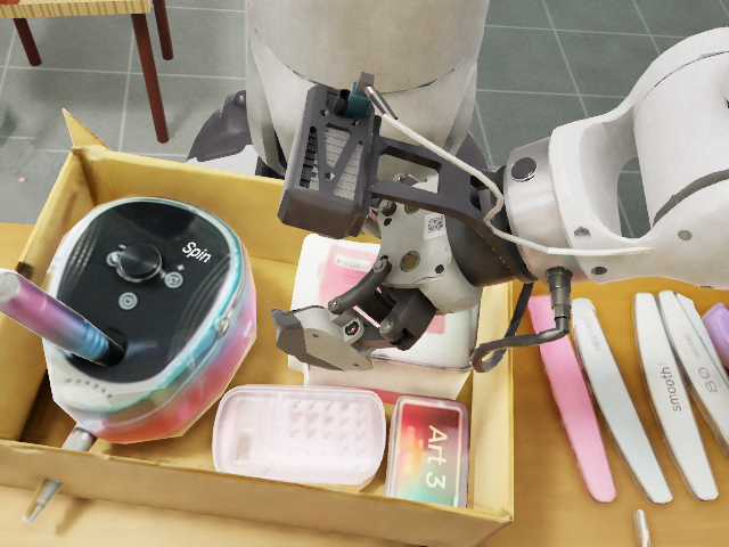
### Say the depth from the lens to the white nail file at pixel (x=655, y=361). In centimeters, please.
That's 58.5 cm.

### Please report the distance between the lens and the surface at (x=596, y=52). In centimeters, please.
Roughly 211.3 cm from the viewpoint.

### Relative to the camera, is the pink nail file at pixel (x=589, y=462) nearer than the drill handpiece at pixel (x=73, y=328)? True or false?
false

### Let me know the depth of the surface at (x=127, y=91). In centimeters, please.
About 182.8 cm.

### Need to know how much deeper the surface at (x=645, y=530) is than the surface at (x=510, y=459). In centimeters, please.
The surface at (x=645, y=530) is 8.6 cm farther back.

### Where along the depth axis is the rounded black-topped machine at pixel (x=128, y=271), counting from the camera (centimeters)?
46.8 cm.

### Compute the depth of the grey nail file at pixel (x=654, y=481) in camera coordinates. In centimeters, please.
I'd estimate 52.8 cm.

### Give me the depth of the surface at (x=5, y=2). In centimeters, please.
The camera is 131.7 cm from the surface at (x=5, y=2).

